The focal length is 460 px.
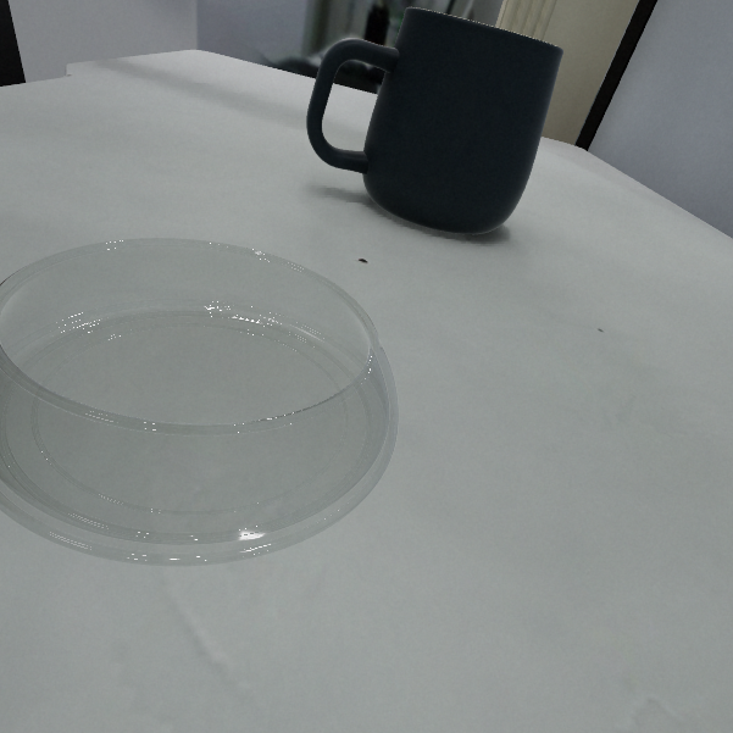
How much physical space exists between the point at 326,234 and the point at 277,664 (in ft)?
0.65

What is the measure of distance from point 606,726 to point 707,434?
118 millimetres

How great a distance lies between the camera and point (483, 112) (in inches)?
9.48

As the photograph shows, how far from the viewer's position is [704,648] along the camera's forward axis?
8.4 centimetres

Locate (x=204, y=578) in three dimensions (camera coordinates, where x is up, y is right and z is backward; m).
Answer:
(-0.037, -0.028, -0.074)

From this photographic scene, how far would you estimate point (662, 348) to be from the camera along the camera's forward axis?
0.679 ft

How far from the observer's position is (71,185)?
212 millimetres

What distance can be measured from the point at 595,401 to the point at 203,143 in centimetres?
28.9

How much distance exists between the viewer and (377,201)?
28.2 centimetres

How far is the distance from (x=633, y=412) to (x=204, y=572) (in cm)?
14.2

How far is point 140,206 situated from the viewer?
0.689 ft

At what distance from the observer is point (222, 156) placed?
1.004ft

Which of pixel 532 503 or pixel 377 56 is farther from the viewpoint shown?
pixel 377 56

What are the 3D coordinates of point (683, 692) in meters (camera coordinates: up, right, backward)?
(-0.059, 0.057, -0.076)

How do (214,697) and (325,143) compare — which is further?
(325,143)

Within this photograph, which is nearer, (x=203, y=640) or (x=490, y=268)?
(x=203, y=640)

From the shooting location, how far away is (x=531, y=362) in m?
0.17
